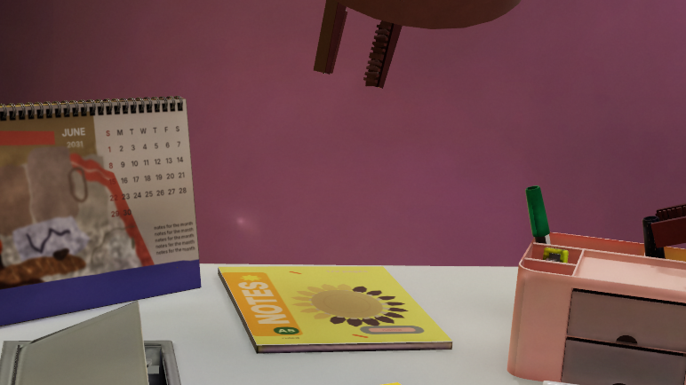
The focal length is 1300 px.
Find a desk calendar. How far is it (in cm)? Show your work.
Pixel: (39, 221)
Edge pixels: (60, 103), (70, 313)
Apparent size = √((70 - 60)² + (313 - 103)²) = 210 px
Physical size ≈ 18.8 cm
Depth = focal length · physical size / apparent size = 1300 · 18.8 / 210 = 116.4 cm
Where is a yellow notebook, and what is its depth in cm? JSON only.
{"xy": [395, 321], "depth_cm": 119.1}
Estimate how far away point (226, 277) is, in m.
1.287
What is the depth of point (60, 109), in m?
1.148
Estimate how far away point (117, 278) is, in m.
1.201
